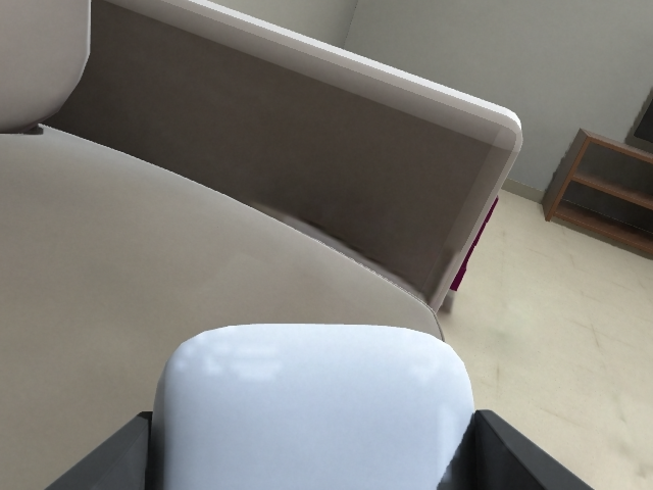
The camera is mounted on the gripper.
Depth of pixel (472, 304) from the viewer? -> 186.8 cm
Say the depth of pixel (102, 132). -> 70.4 cm
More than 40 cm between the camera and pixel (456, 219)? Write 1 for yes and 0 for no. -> 1
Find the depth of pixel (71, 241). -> 37.4 cm
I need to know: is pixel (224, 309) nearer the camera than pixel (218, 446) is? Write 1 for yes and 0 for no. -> 0
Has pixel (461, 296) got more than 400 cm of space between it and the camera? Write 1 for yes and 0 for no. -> 0
